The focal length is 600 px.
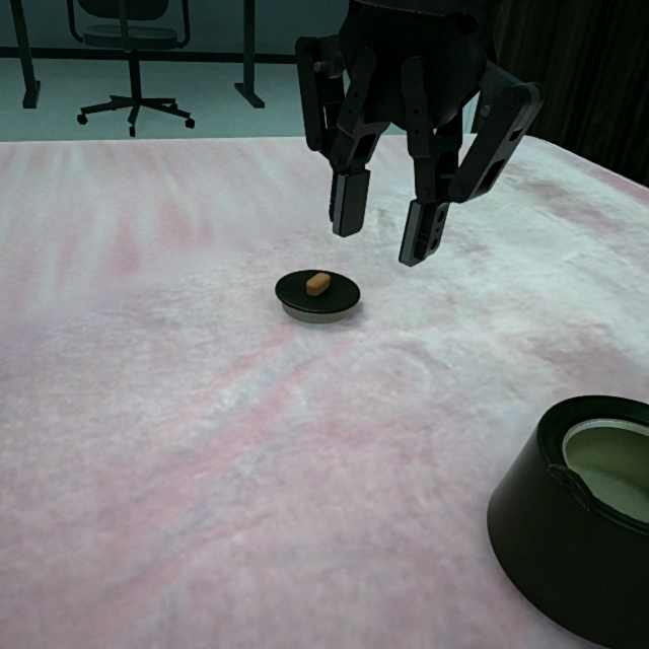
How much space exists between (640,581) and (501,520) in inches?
2.22

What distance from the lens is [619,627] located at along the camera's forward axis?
215 millimetres

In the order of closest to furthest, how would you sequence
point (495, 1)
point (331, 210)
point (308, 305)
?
point (495, 1) → point (331, 210) → point (308, 305)

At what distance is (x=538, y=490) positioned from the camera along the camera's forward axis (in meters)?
0.23

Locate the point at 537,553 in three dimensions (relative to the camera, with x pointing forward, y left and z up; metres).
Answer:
(0.228, -0.081, -0.087)

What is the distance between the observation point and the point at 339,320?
1.331ft

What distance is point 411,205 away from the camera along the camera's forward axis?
1.028ft

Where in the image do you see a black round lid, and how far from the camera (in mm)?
(334, 305), 396 mm

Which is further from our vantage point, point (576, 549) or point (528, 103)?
point (528, 103)

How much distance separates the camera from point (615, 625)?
215 millimetres

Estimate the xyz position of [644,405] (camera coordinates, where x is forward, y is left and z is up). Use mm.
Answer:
(259, -138, -35)

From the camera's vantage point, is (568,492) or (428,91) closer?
(568,492)

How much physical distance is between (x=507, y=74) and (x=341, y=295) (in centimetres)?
18.1

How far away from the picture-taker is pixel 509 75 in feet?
0.89

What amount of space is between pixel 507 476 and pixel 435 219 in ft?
0.44

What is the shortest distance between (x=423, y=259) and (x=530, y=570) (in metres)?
0.17

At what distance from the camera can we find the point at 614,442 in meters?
0.28

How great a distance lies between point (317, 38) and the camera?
1.060 feet
